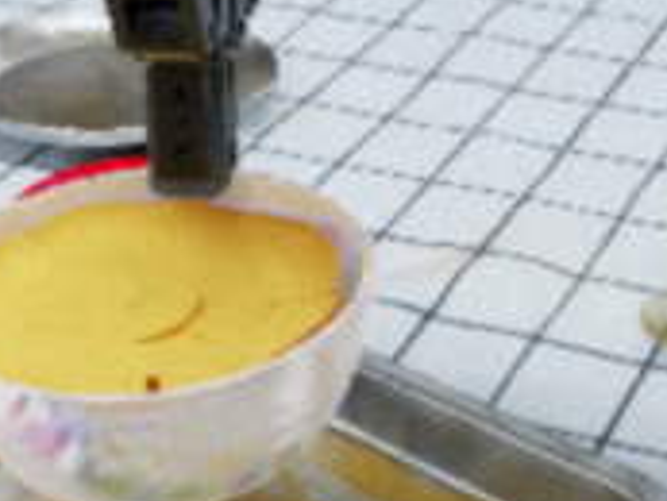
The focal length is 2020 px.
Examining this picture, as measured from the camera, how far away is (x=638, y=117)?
2.690ft

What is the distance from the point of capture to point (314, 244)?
541 millimetres

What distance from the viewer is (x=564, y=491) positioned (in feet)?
1.87

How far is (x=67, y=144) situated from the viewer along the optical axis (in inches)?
31.12

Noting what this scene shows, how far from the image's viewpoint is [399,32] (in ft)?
2.97

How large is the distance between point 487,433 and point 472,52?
324 millimetres

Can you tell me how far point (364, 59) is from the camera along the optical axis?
2.876ft

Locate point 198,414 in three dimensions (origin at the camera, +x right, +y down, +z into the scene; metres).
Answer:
(-0.031, 0.038, 0.473)

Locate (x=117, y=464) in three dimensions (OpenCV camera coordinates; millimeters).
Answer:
(-51, 50, 481)

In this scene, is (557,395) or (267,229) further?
(557,395)

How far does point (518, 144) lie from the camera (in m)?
0.80

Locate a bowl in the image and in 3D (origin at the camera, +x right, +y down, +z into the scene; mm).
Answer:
(179,441), at (-36, 45, 477)

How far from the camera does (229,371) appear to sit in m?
0.49

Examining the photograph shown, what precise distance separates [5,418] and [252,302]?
0.246 feet

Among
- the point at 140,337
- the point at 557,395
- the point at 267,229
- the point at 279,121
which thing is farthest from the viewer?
the point at 279,121

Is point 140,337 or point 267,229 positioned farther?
point 267,229

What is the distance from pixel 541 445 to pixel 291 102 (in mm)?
292

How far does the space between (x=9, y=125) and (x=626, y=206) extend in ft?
0.79
